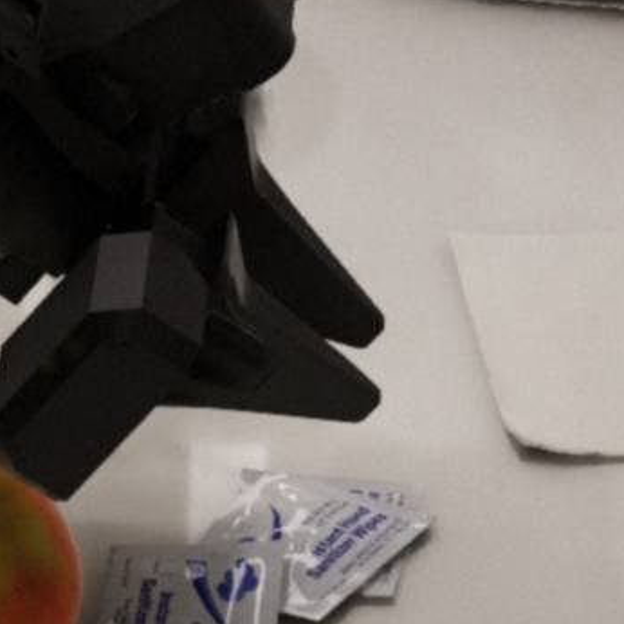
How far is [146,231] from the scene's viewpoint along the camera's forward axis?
1.059 metres

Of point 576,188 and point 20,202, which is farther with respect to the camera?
point 576,188

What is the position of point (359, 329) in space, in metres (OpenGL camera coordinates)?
(0.013, -0.005, -1.158)

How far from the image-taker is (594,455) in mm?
1264

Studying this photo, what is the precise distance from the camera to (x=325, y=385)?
1.121 meters

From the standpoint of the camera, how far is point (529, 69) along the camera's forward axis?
1454 millimetres

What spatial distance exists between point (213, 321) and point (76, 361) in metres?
0.077

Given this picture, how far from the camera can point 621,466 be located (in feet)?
4.132

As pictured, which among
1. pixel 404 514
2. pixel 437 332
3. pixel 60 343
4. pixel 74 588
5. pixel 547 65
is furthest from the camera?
pixel 547 65

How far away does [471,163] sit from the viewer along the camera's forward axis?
140.2cm

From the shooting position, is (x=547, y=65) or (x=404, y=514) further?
(x=547, y=65)

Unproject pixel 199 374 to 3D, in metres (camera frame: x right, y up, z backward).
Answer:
(-0.029, -0.016, -1.111)

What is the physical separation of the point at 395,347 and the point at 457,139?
0.413 feet

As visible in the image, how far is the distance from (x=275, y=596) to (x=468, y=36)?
0.336 meters

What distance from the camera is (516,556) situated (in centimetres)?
122.1

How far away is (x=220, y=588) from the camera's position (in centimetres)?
119.3

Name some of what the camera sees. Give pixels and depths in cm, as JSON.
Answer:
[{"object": "wipe packet", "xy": [303, 511], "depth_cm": 122.7}, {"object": "white napkin", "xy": [567, 302], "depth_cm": 133.0}]

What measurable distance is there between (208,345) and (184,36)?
0.091 metres
